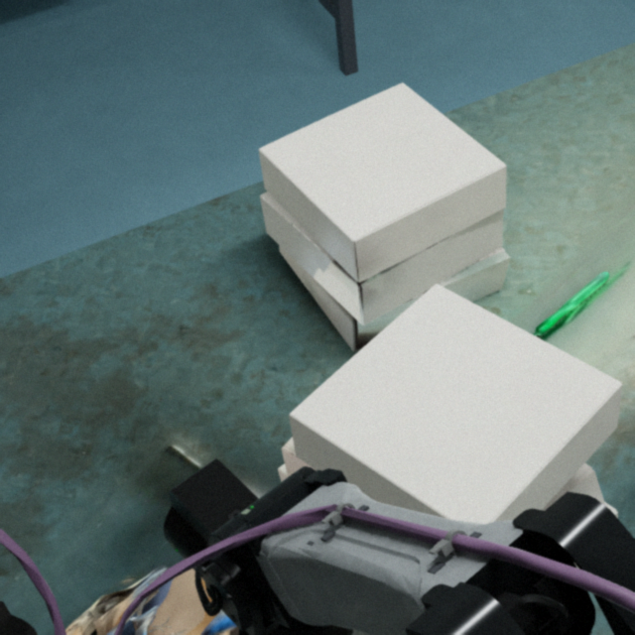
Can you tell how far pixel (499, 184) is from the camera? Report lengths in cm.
Close to 113 centimeters.

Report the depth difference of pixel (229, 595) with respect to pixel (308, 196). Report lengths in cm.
-46 centimeters, approximately.

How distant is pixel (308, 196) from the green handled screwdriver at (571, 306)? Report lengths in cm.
28 centimeters or so.

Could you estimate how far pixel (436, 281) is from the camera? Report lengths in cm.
That's 116 centimeters.

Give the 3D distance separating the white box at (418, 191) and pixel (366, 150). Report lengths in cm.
Looks like 8 centimeters.

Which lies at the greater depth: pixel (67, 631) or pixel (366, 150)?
Pixel (366, 150) sits farther back.

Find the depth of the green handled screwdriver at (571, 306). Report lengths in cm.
The depth is 119 centimeters.

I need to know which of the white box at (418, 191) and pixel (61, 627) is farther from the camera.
The white box at (418, 191) is more distant.

